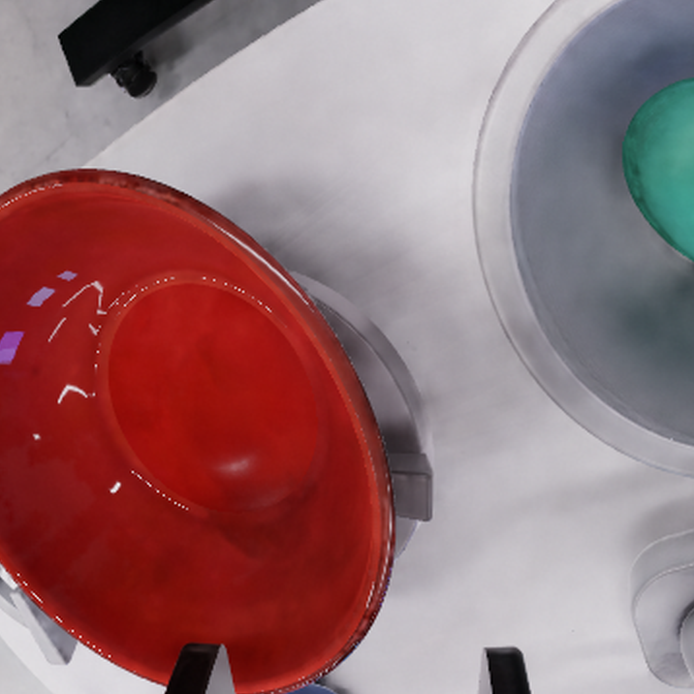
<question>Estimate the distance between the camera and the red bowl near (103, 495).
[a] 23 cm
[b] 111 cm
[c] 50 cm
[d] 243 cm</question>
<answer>[a]</answer>
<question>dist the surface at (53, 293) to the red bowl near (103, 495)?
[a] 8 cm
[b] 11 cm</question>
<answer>[a]</answer>
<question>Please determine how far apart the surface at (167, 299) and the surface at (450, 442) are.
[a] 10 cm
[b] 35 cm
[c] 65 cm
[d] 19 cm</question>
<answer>[a]</answer>
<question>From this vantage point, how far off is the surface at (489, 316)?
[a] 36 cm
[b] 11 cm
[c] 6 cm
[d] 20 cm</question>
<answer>[d]</answer>
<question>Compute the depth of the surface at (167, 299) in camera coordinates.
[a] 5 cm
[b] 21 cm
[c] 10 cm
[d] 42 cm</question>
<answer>[b]</answer>
